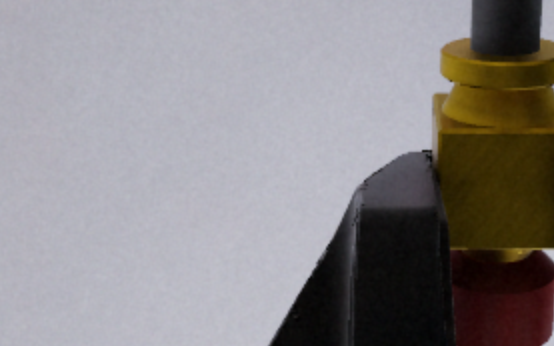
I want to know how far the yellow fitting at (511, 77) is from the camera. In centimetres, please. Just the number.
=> 9.0
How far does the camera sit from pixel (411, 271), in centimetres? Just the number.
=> 7.1
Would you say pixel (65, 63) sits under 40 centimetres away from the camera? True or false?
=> false
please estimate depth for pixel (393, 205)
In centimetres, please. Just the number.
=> 7.9
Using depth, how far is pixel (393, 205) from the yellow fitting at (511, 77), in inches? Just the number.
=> 0.8
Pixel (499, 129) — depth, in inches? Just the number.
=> 3.6
